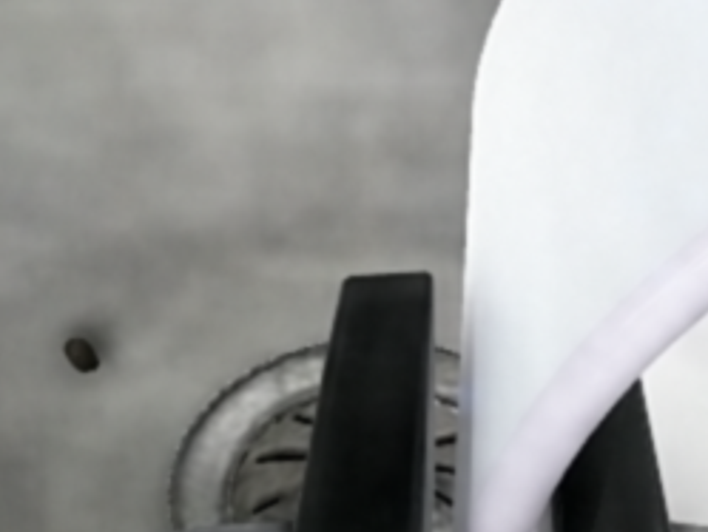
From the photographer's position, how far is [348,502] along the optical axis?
0.066 metres

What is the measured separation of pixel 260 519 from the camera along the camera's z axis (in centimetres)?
33.6

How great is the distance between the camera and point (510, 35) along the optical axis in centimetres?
11.4

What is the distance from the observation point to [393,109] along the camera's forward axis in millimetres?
254

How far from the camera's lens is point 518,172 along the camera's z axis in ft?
0.280

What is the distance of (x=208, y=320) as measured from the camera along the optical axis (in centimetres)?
29.0

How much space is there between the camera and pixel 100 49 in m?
0.252
